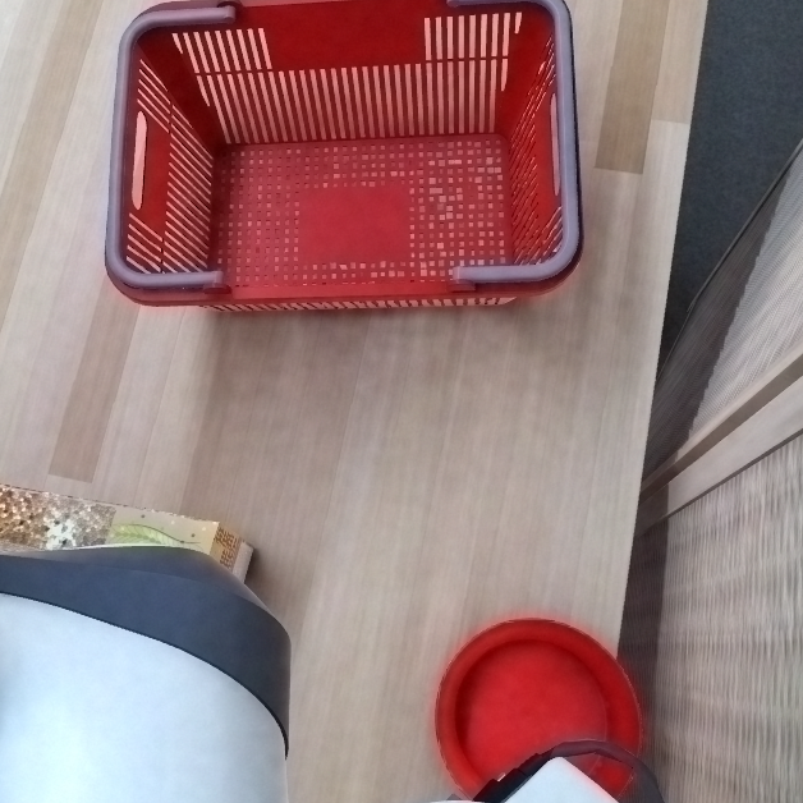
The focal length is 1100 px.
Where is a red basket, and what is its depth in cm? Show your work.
Pixel: (338, 21)
Opposite edges: (110, 151), (579, 139)
Span in pixels = √((579 - 110)² + (151 - 139)²) = 469 px
Real span ≈ 27.7 cm
Distance = focal length × real span / span in pixels = 1100 × 27.7 / 469 = 65.0 cm
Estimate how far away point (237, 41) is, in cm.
72.2
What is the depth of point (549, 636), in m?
0.674
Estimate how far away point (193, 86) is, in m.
0.763
